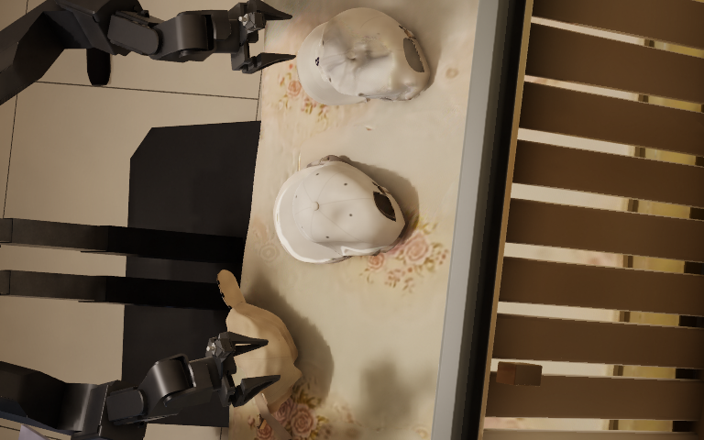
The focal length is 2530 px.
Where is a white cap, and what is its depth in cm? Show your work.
Position in the image: (303, 206)
Edge pixels: (329, 162), (344, 255)
Size in pixels = √((344 - 329)² + (255 - 162)²) = 94 px
Actual size ≈ 16.6 cm
Depth = focal length · actual size / size in pixels = 2530 · 16.6 / 94 = 446.8 cm
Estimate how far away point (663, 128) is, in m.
3.846
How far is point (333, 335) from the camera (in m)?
4.437
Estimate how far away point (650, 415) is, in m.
3.892
